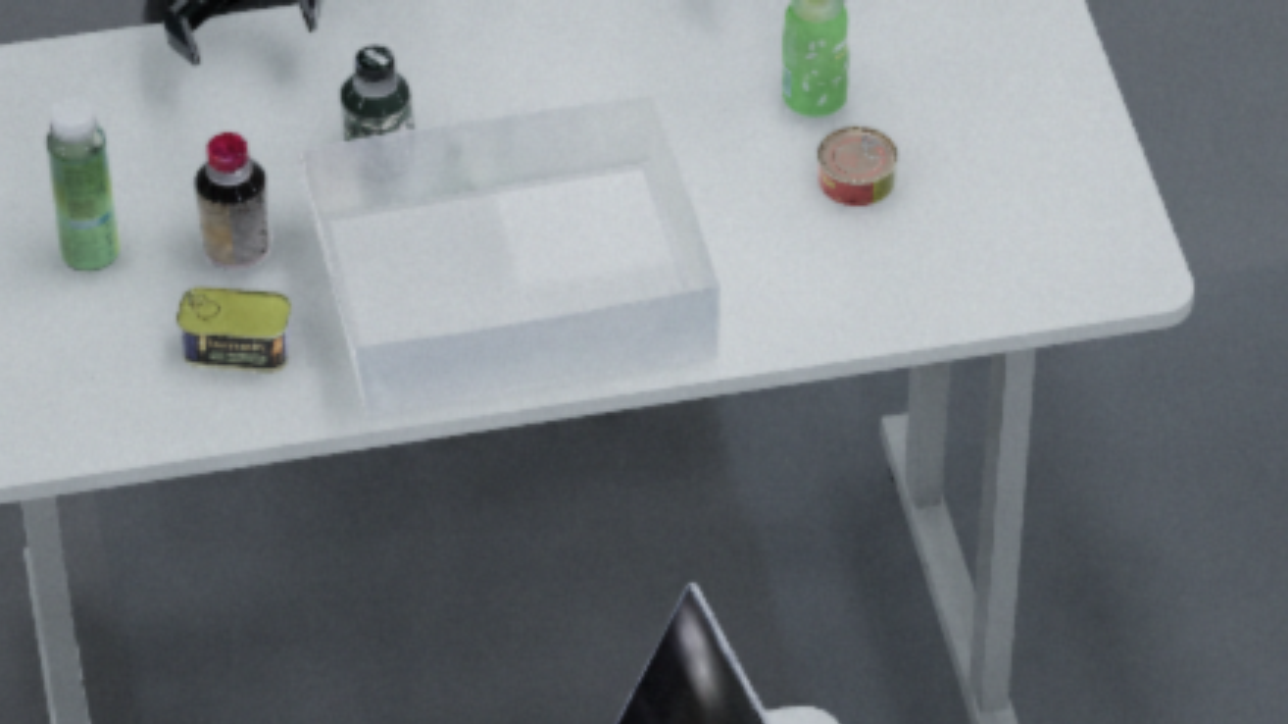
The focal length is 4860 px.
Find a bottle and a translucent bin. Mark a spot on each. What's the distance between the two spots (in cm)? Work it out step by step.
Bottle: at (245, 201), depth ≈ 440.5 cm
Translucent bin: at (477, 269), depth ≈ 447.3 cm
Gap across the image ≈ 21.5 cm
Depth gap = 447.3 - 440.5 = 6.8 cm
Distance = sqrt(gap across the image^2 + depth gap^2) = sqrt(21.5^2 + 6.8^2) = 22.5 cm
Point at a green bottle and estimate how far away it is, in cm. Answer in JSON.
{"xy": [83, 251], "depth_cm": 444.5}
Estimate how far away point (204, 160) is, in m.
4.57
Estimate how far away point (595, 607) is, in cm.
524.1
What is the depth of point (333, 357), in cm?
440.1
